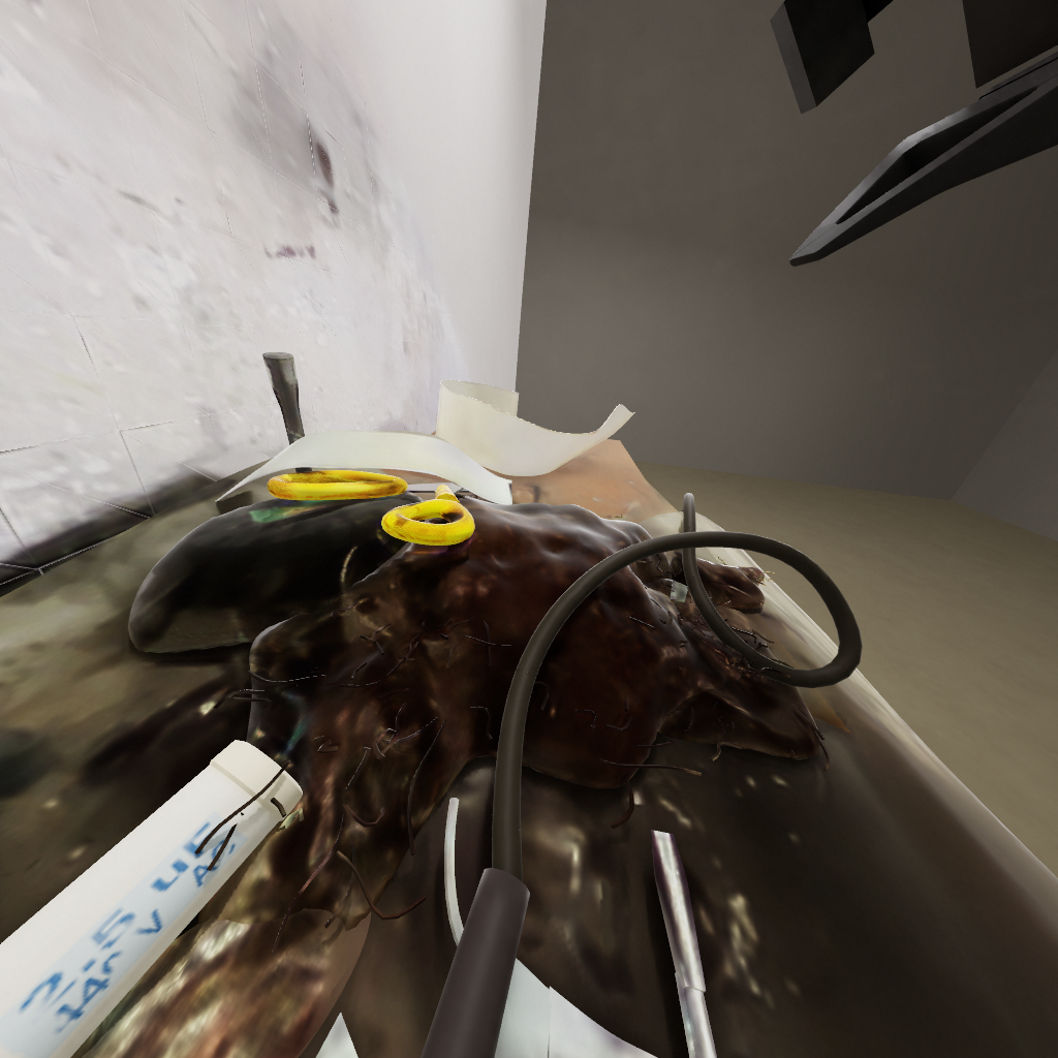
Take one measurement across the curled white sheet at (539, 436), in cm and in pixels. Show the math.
Real size ≈ 22.3 cm
Endpoints: (436, 420), (596, 445)
Size in the image = √((596 - 436)² + (445 - 420)²) = 162 px
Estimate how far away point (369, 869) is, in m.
0.104
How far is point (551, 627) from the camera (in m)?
0.147
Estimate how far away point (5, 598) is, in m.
0.165
